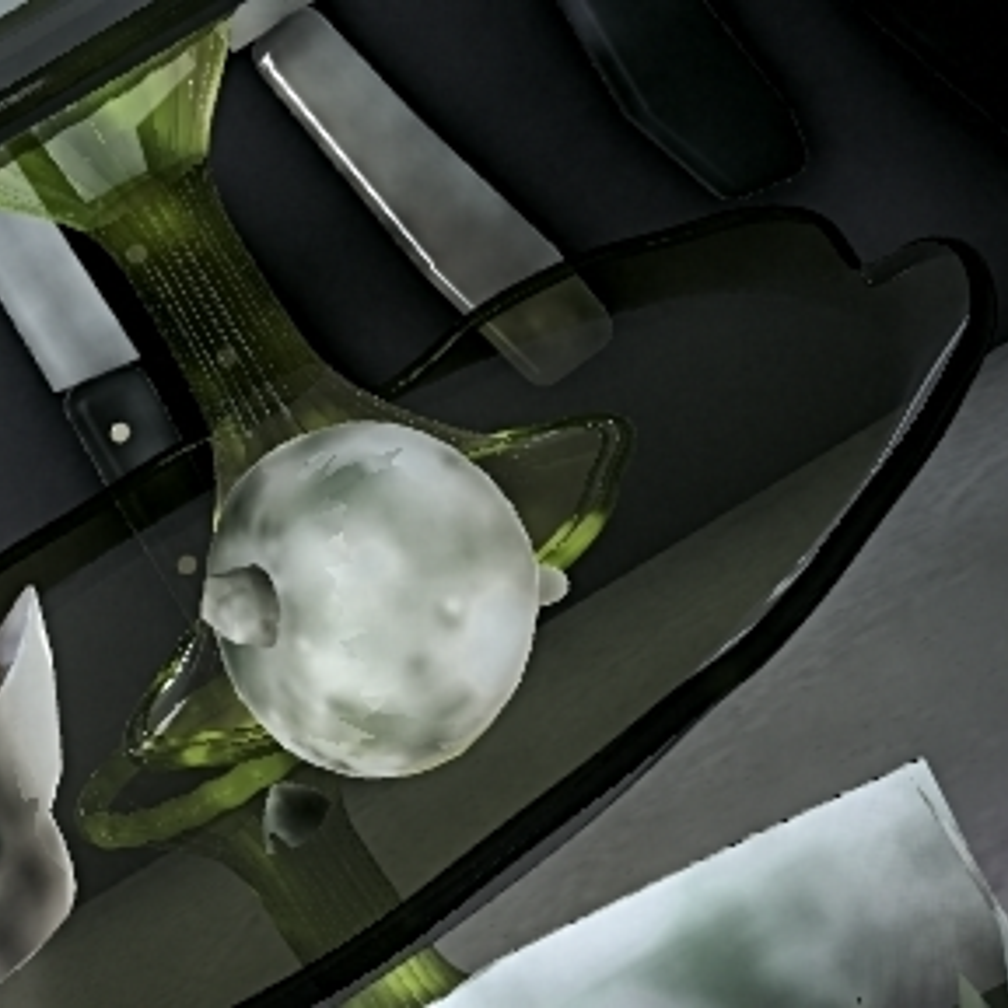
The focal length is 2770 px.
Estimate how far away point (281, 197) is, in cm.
75.4
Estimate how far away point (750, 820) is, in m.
0.610
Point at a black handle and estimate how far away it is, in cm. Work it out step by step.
Location: (719, 106)
Endpoints: (633, 123), (735, 42)
Apparent size = √((735 - 633)² + (123 - 42)²) = 130 px
Physical size ≈ 3.5 cm
Distance = focal length · physical size / apparent size = 2770 · 3.5 / 130 = 74.6 cm
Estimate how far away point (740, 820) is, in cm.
61.3
